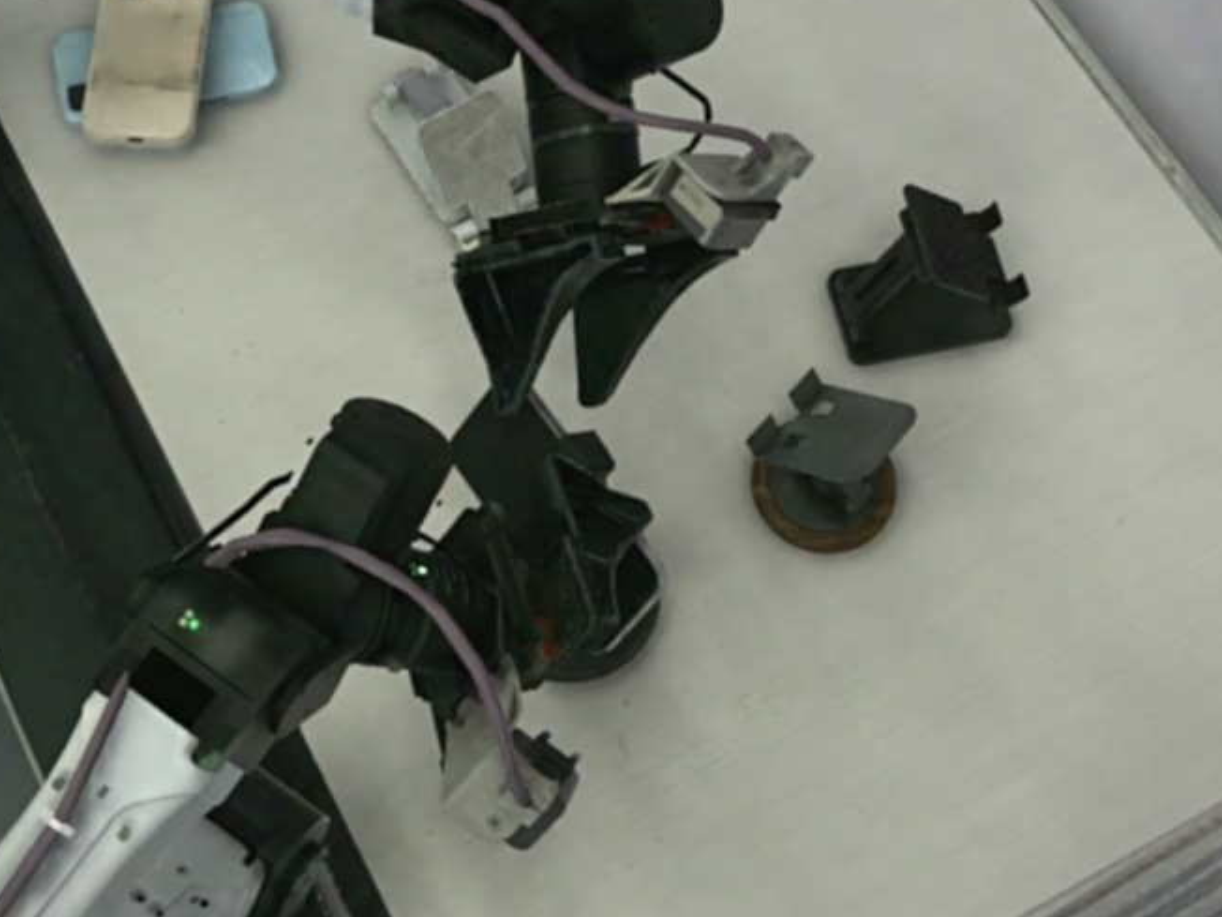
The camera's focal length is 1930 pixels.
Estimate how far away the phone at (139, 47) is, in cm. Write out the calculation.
True size: about 7.7 cm
Opposite edges: (94, 42), (204, 56)
Size in pixels = sqrt((204 - 94)^2 + (56 - 42)^2) = 111 px
Depth = focal length * true size / size in pixels = 1930 * 7.7 / 111 = 133.9 cm
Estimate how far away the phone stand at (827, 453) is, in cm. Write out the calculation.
True size: about 11.0 cm
Opposite edges: (793, 545), (851, 390)
Size in pixels = sqrt((851 - 793)^2 + (545 - 390)^2) = 165 px
Depth = focal length * true size / size in pixels = 1930 * 11.0 / 165 = 128.7 cm
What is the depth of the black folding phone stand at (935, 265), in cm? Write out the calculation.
True size: about 11.9 cm
Opposite edges: (826, 287), (998, 253)
Size in pixels = sqrt((998 - 826)^2 + (287 - 253)^2) = 175 px
Depth = focal length * true size / size in pixels = 1930 * 11.9 / 175 = 131.2 cm
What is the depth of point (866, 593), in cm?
123.3
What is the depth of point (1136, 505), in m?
1.266
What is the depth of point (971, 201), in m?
1.358
